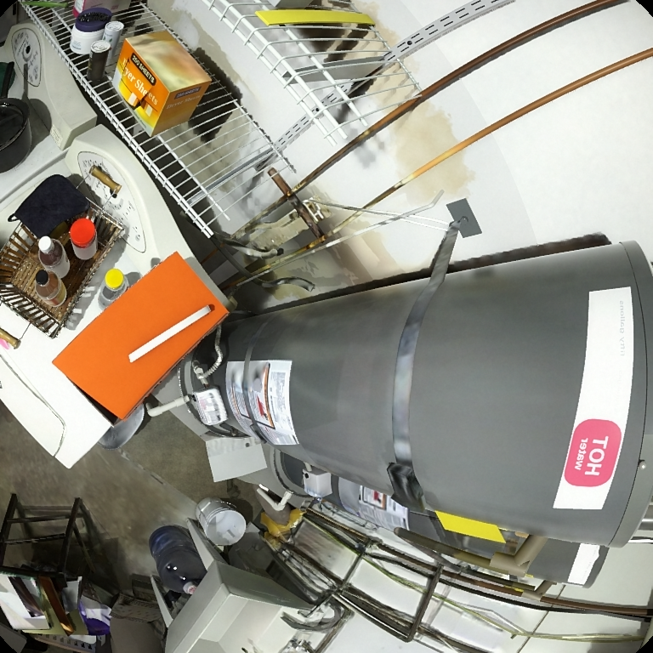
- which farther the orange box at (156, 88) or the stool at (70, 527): the stool
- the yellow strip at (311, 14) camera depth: 261mm
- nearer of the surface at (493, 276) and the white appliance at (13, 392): the surface at (493, 276)
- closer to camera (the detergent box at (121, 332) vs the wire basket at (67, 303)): the detergent box
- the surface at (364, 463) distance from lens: 491mm
